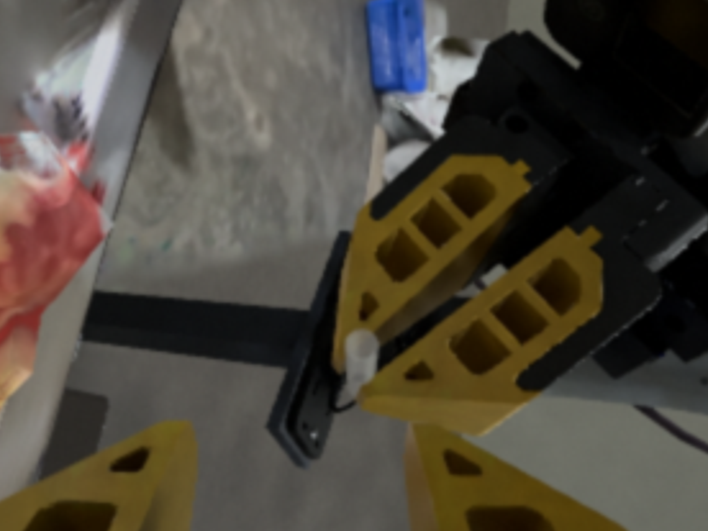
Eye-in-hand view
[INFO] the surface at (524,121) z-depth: 16 centimeters
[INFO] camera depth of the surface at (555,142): 16 centimeters
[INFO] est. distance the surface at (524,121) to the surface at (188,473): 12 centimeters
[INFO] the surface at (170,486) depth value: 10 centimeters
